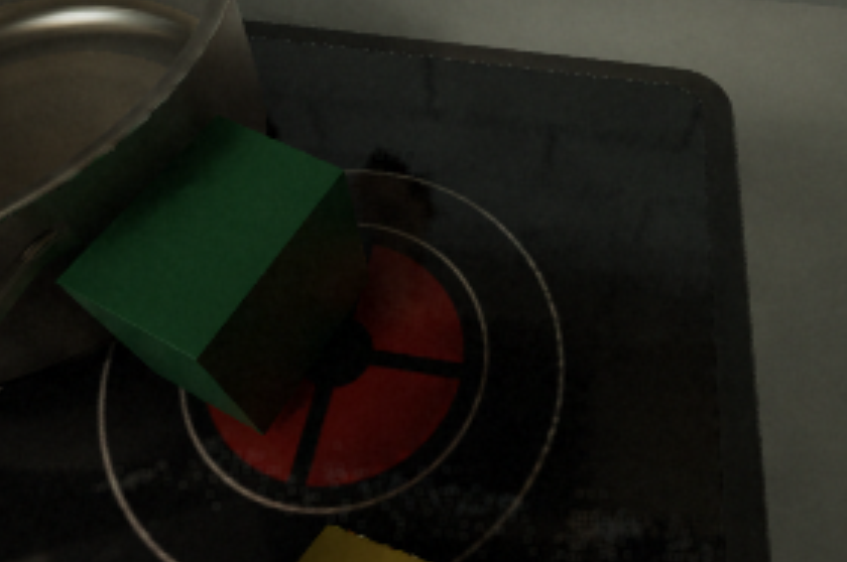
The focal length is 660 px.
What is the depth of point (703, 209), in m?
0.15
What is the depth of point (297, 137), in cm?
16.2
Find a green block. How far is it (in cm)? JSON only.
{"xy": [261, 288], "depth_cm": 9.9}
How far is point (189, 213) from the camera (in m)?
0.10
